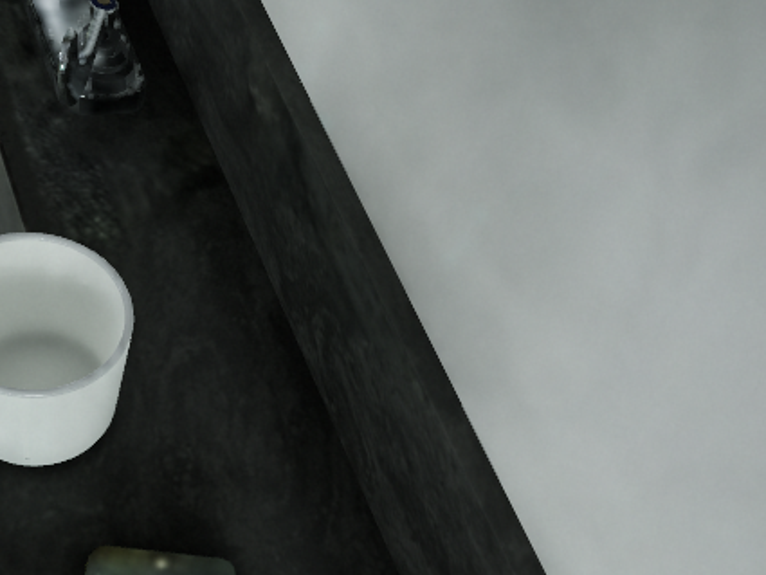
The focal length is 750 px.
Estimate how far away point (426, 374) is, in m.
0.35
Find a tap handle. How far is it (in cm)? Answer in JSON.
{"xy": [100, 9], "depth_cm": 42.6}
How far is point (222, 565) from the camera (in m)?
0.36
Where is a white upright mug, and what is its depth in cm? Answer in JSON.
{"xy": [9, 337], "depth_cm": 38.0}
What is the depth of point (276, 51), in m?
0.41
